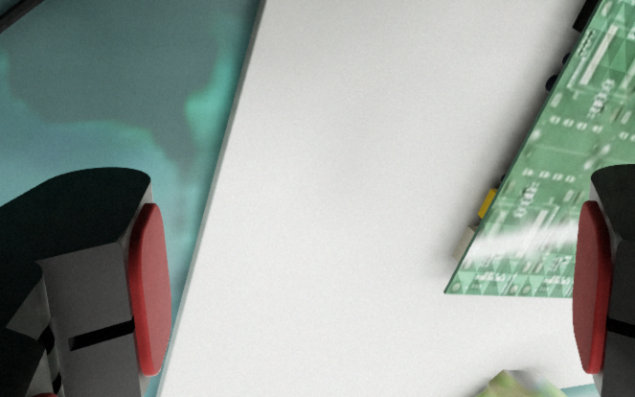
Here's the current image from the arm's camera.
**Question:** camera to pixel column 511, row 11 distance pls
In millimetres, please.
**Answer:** Somewhere near 287 mm.

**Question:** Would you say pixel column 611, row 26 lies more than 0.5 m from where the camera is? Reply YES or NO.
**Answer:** NO

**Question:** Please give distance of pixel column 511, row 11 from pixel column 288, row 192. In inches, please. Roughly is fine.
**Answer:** Around 4 in, point to point.

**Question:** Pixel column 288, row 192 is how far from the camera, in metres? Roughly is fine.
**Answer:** Depth: 0.29 m.

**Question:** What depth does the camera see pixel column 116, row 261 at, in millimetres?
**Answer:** The depth is 163 mm.

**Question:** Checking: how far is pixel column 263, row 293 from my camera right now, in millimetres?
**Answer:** Looks like 312 mm.

